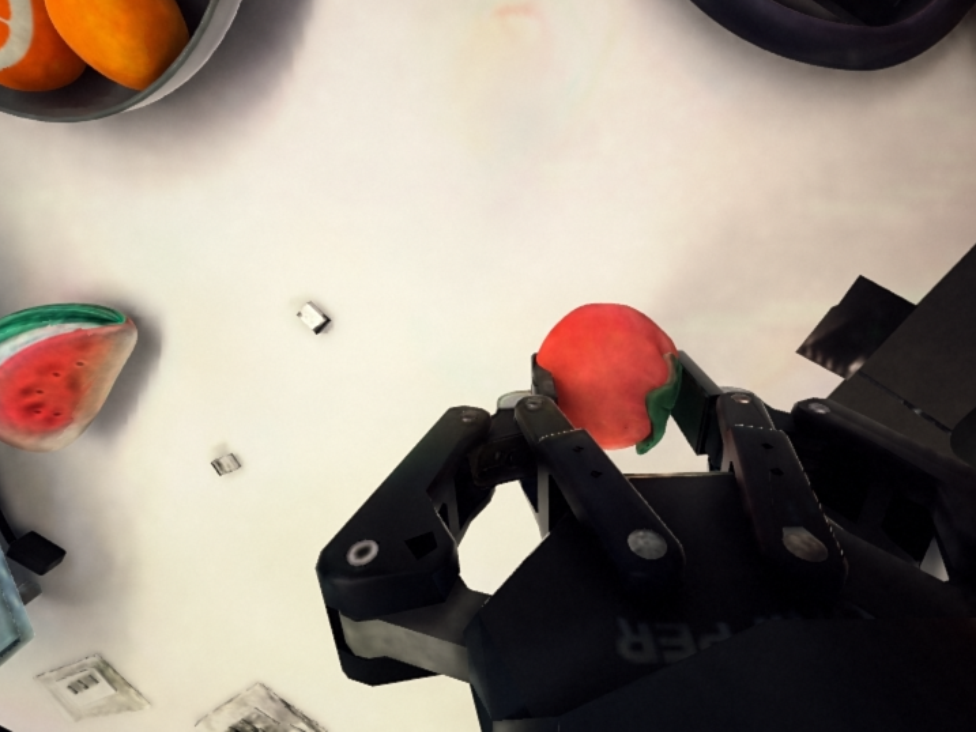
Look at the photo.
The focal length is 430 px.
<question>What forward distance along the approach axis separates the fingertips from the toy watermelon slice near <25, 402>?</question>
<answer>Around 0.087 metres forward.</answer>
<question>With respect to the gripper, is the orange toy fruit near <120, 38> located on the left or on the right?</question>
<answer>left</answer>
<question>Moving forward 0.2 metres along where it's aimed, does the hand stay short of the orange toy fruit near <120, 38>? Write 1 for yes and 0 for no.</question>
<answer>0</answer>
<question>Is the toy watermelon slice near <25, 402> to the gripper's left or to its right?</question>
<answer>The toy watermelon slice near <25, 402>? left.</answer>
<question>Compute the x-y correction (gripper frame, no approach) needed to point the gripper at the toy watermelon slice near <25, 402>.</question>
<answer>Go 0.344 metres left and 0.062 metres down.</answer>
